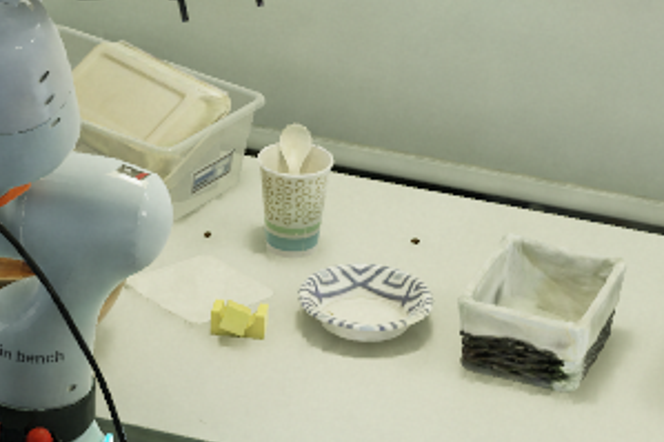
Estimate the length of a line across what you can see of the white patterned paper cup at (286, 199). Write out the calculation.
Physical size ≈ 7.2 cm
Endpoints: (262, 199), (323, 199)
Size in pixels = 323 - 262 = 61 px
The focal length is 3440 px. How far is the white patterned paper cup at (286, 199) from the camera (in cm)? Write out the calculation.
Depth = focal length * physical size / size in pixels = 3440 * 7.2 / 61 = 406.0 cm
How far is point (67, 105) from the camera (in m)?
3.102
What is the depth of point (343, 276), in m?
3.920
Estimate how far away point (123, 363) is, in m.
3.786
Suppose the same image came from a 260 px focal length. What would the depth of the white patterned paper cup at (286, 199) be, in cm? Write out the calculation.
Depth = focal length * physical size / size in pixels = 260 * 7.2 / 61 = 30.7 cm
